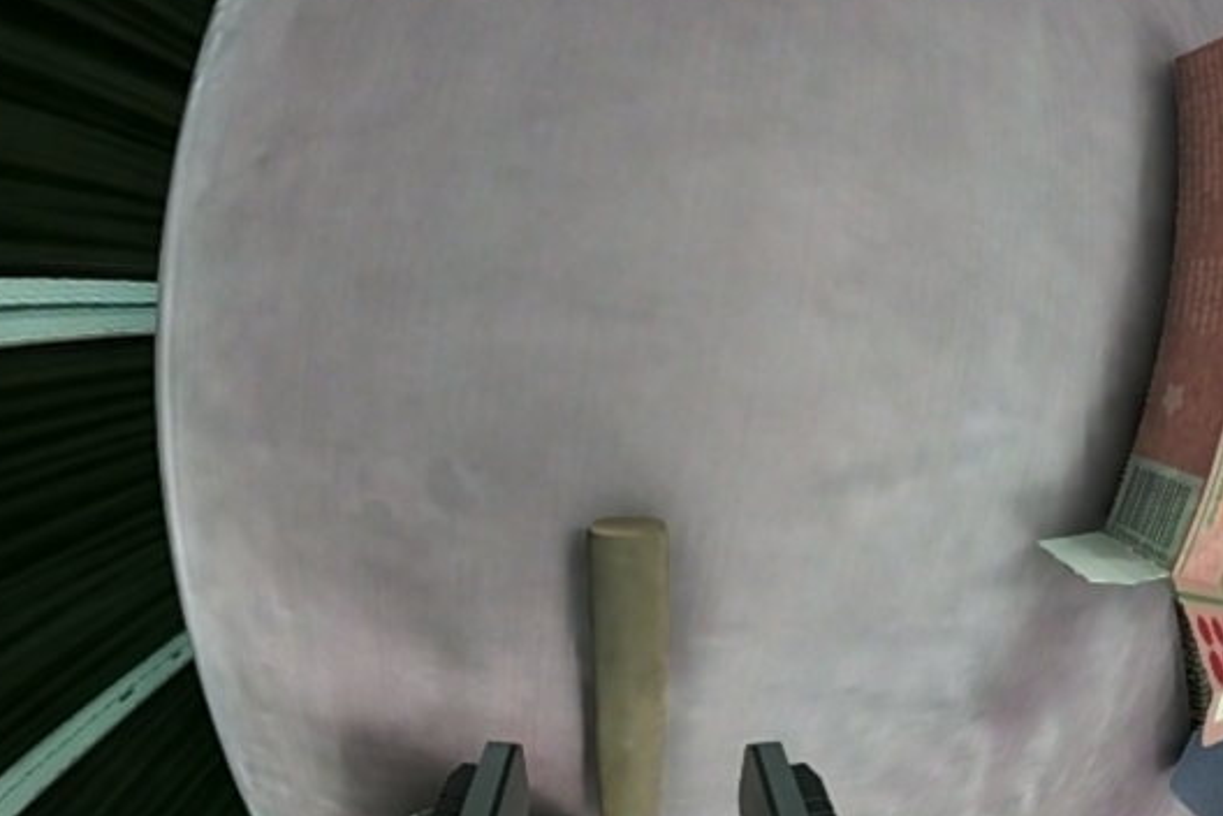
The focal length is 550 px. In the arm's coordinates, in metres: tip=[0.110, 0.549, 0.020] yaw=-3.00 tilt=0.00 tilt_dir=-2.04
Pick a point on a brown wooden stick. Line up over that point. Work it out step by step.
Brown wooden stick: pixel (626, 606)
Where the gripper would land: (633, 730)
Gap right in the image ≈ -0.001 m
Gap up in the image ≈ 0.035 m
Image right, in the arm's axes = (cos(yaw), sin(yaw)) = (cos(-3.00), sin(-3.00)) = (-0.990, -0.141)
Image up, in the arm's axes = (-sin(yaw), cos(yaw)) = (0.141, -0.990)
Move = gap right × image right + gap up × image up = -0.001 × (-0.990, -0.141) + 0.035 × (0.141, -0.990) = (0.006, -0.035) m
Goal = tip + move = (0.110, 0.549) + (0.006, -0.035) = (0.116, 0.514) m
Distance to move = √(0.006² + (-0.035)²) = 0.036 m
Already lined up (within 0.02 m)? 0.036 ≥ 0.02, so no
